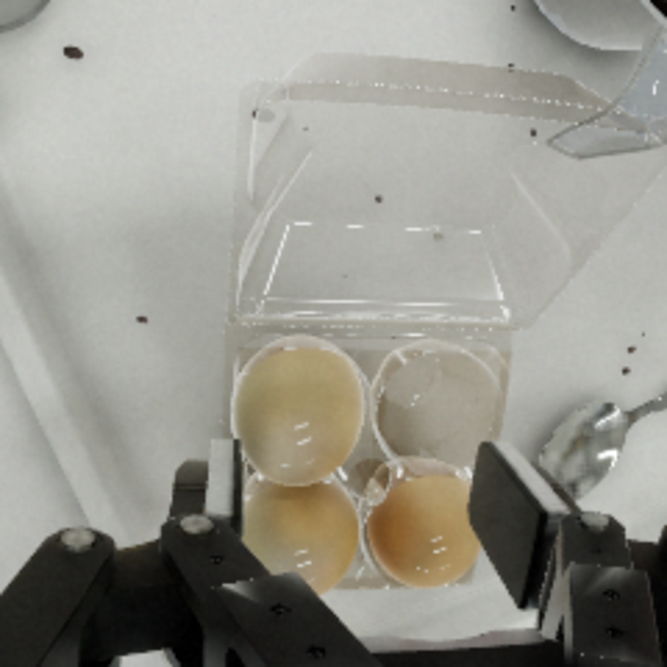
estimated depth of the egg carton located at 443,159 ... 8 inches
estimated depth of the red handled spoon located at 587,462 ... 12 inches
estimated depth of pixel 490,451 ... 6 inches
estimated depth of pixel 170,598 ... 4 inches
estimated depth of pixel 23,212 ... 10 inches
estimated depth of pixel 343,401 ... 9 inches
pixel 607,251 z distance from camera ... 12 inches
pixel 590,537 camera distance ... 5 inches
